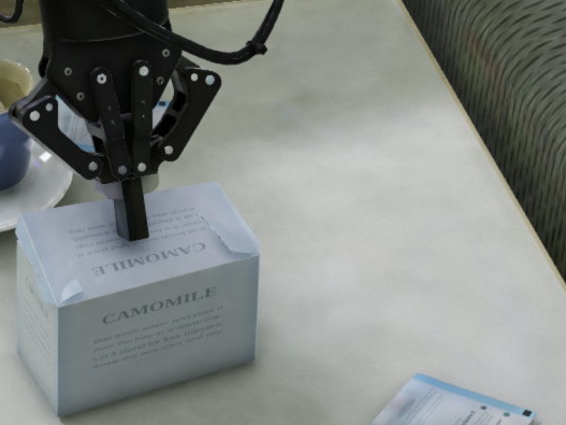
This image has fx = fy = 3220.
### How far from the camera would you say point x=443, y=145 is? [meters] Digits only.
2.16

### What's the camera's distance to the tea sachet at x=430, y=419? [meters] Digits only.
1.93

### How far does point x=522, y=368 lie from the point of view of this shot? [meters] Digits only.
1.98

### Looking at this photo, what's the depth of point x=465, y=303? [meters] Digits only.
2.03

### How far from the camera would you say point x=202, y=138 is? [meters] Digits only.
2.16

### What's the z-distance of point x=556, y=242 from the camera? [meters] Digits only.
2.27

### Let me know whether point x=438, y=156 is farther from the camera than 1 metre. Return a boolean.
true

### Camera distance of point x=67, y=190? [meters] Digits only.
2.10

